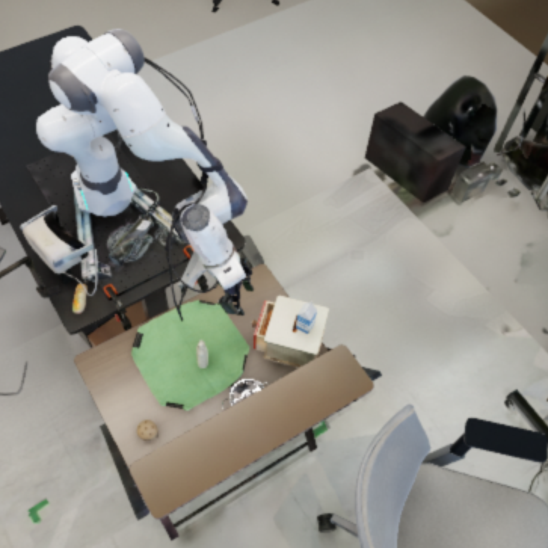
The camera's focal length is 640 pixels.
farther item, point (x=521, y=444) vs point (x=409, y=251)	point (x=409, y=251)
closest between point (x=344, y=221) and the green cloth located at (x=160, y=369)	the green cloth located at (x=160, y=369)
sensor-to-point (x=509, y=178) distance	315cm
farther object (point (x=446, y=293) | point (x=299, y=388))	point (x=446, y=293)
